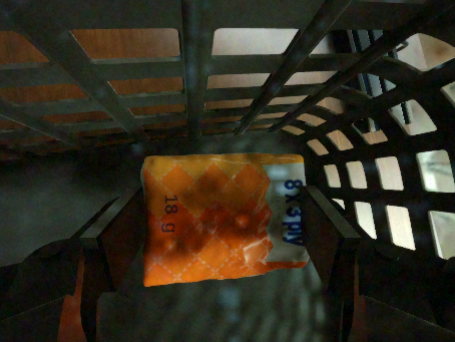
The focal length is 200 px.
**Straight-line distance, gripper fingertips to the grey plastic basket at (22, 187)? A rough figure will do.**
16 cm

